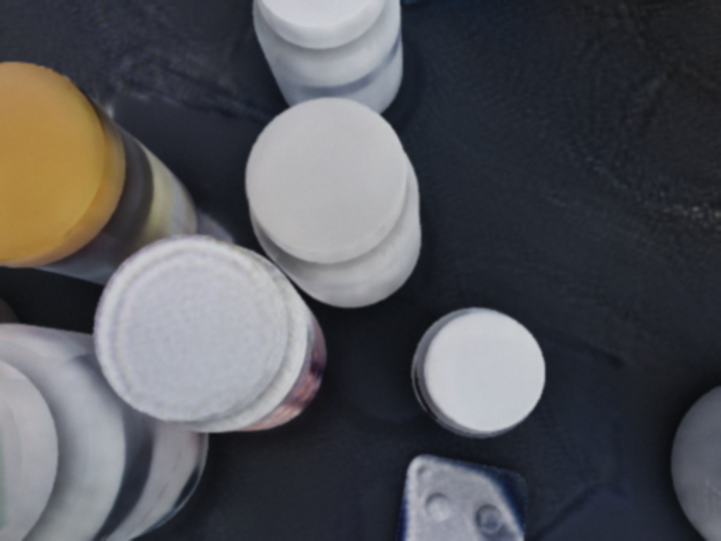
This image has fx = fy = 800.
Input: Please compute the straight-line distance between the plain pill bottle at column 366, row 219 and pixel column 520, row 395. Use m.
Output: 0.053 m
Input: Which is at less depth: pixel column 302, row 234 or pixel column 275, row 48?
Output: pixel column 302, row 234
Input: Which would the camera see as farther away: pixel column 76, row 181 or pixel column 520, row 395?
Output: pixel column 520, row 395
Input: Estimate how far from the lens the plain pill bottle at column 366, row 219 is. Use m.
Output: 0.169 m
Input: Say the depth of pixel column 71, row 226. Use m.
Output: 0.154 m
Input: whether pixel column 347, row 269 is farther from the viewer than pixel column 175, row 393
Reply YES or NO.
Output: YES
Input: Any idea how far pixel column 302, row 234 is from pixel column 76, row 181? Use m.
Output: 0.046 m
